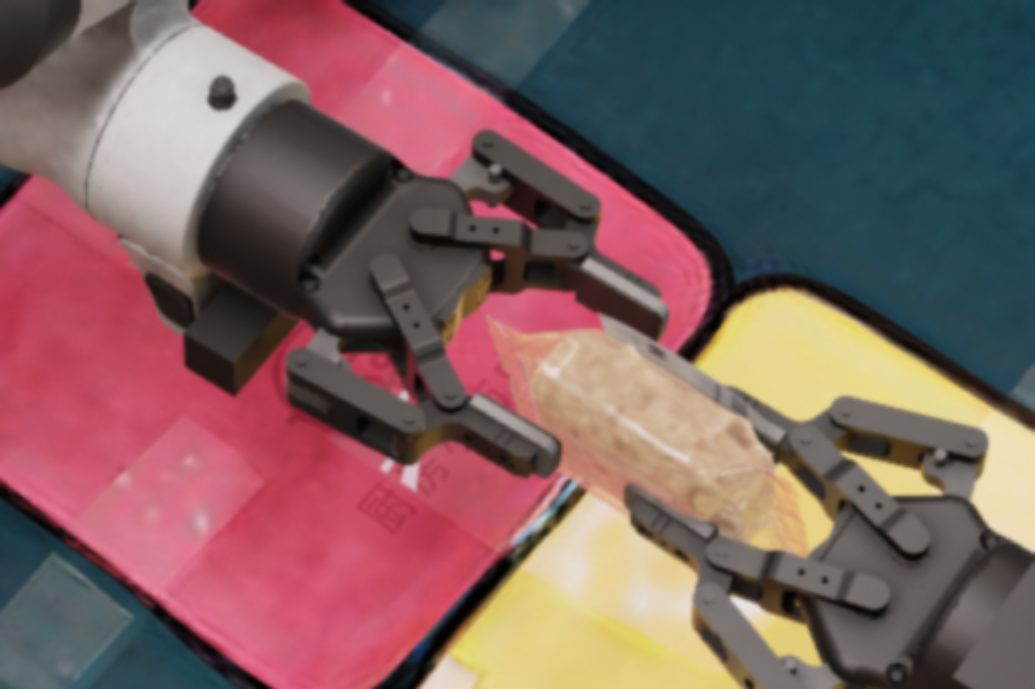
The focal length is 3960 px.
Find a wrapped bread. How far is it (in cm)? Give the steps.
Position in the image: (704, 470)
Endpoints: (492, 335), (805, 531)
Size in the image = √((805 - 492)² + (531 - 335)²) = 369 px
Real size ≈ 13.6 cm
Depth = focal length × real size / size in the image = 3960 × 13.6 / 369 = 146.0 cm
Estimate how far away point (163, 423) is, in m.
1.730
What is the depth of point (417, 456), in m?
1.489
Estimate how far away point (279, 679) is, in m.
1.677
